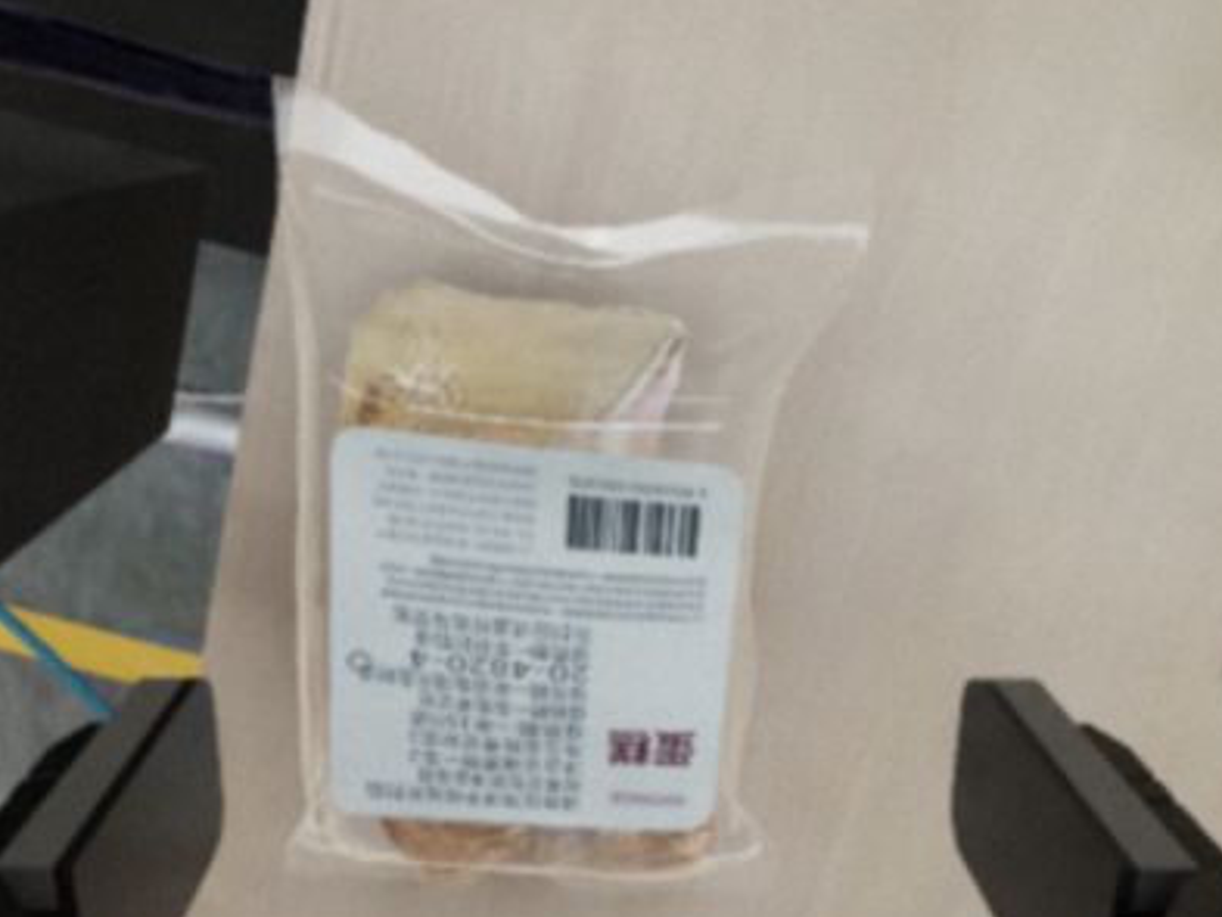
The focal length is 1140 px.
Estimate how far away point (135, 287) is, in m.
0.498
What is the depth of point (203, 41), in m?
0.743
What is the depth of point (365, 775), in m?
0.196
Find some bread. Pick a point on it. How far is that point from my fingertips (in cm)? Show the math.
Where the fingertips would meet: pixel (586, 724), depth ≈ 13.7 cm
Bread: pixel (461, 648), depth ≈ 18.7 cm
Ahead = object depth - fingertip depth = 18.7 - 13.7 = 5.0 cm
Right of the fingertips ≈ -2.0 cm
Down from the fingertips ≈ -0.1 cm
Total distance = √(ahead² + right² + down²) = √(5.0² + (-2.0)² + (-0.1)²) = 5.4 cm
